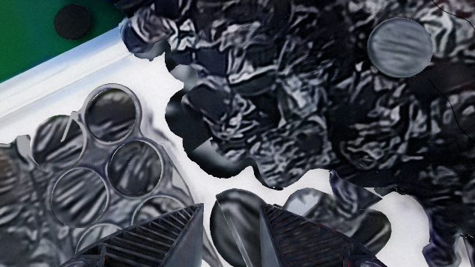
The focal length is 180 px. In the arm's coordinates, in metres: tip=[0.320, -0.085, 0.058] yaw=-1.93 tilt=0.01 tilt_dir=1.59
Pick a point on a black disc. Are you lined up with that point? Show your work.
Black disc: pixel (65, 19)
Where the gripper would land: (242, 202)
Offset right in the picture ~ -0.139 m
Offset up in the picture ~ 0.138 m
Picture right, in the arm's axes = (cos(yaw), sin(yaw)) = (cos(-1.93), sin(-1.93)) = (-0.352, -0.936)
Picture up, in the arm's axes = (-sin(yaw), cos(yaw)) = (0.936, -0.352)
Move = offset right * picture right + offset up * picture up = -0.139 * (-0.352, -0.936) + 0.138 * (0.936, -0.352) = (0.178, 0.082) m
New position = tip + move = (0.320, -0.085) + (0.178, 0.082) = (0.498, -0.003) m
Length of the move = sqrt(0.178**2 + 0.082**2) = 0.196 m
Lined up (within 0.02 m)? 0.196 >= 0.02, so no
